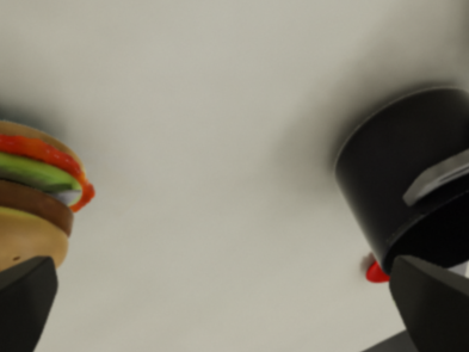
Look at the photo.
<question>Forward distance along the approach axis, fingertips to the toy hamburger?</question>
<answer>About 5.3 cm along the axis.</answer>
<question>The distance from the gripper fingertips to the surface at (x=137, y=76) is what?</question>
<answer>12.9 cm from the fingertips.</answer>
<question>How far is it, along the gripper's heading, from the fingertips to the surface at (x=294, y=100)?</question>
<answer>Estimated 15.4 cm.</answer>
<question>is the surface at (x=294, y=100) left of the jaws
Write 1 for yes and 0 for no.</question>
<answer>0</answer>
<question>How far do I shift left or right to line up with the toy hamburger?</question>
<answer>8.3 cm left, roughly.</answer>
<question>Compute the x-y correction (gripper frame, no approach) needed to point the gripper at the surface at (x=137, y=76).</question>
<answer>Move 3.9 cm left and 2.2 cm up.</answer>
